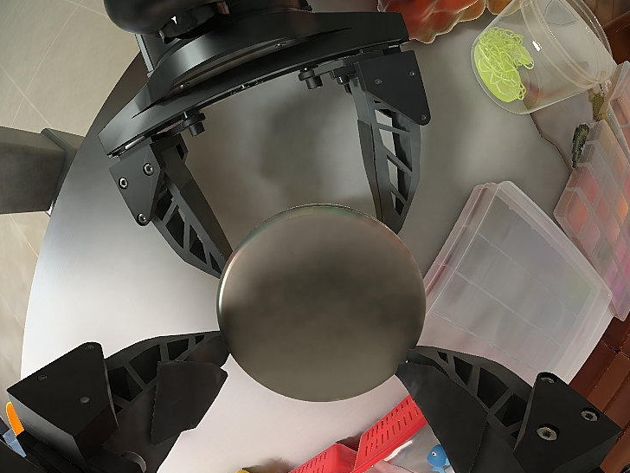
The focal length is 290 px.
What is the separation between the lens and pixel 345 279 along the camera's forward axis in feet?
0.329

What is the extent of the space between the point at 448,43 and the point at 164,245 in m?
0.293

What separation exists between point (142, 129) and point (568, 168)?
331 millimetres

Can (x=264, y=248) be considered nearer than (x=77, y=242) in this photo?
Yes

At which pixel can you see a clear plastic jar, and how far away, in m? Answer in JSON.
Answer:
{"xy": [522, 79], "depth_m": 0.141}

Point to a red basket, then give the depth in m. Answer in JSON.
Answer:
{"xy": [410, 430], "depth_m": 0.164}

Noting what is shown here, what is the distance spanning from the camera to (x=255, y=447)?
0.235 m

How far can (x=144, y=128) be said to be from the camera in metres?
0.103

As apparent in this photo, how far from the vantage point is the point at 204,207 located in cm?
13.4

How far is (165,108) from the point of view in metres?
0.100

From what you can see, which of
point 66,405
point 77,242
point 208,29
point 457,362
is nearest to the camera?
point 66,405

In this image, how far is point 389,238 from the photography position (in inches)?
3.88

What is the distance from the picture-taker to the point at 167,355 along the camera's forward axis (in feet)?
0.241

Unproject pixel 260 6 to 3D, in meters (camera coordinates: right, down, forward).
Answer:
(-0.018, -0.077, 0.073)

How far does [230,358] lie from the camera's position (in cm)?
22.2

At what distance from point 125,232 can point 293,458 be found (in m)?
0.276

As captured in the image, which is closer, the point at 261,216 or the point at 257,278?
the point at 257,278

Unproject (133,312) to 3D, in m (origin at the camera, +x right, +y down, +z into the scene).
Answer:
(-0.166, 0.070, 0.220)

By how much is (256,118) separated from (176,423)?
7.74 inches
